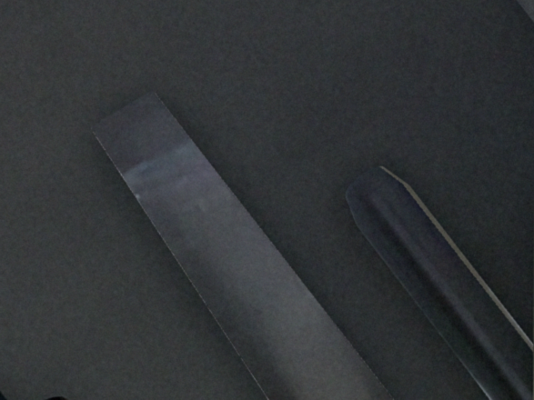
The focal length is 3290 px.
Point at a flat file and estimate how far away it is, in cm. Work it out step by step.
Pixel: (274, 321)
Opposite edges: (200, 295), (270, 241)
Size in the image = √((270 - 200)² + (295 - 241)²) = 88 px
Real size ≈ 1.5 cm
Distance from the camera = focal length × real size / size in the image = 3290 × 1.5 / 88 = 56.1 cm
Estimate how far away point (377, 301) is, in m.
0.546
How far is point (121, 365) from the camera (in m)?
0.546
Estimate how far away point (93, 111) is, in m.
0.562
